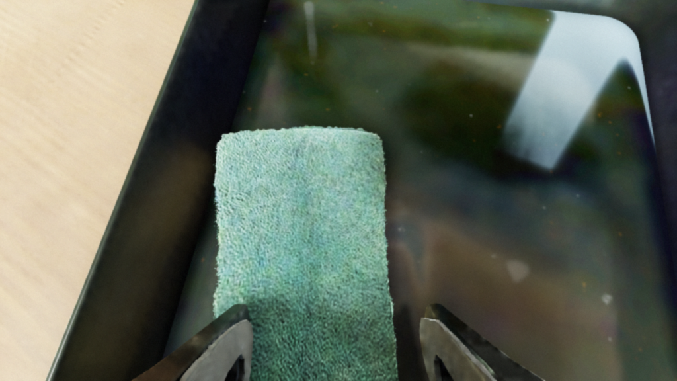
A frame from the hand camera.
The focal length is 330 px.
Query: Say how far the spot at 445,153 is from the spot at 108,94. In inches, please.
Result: 6.0 inches
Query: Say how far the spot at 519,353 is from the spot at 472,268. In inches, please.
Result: 1.2 inches
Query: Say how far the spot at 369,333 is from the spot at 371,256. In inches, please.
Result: 0.8 inches
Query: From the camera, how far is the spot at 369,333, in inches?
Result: 3.7 inches
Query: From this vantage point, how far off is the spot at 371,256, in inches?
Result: 3.9 inches
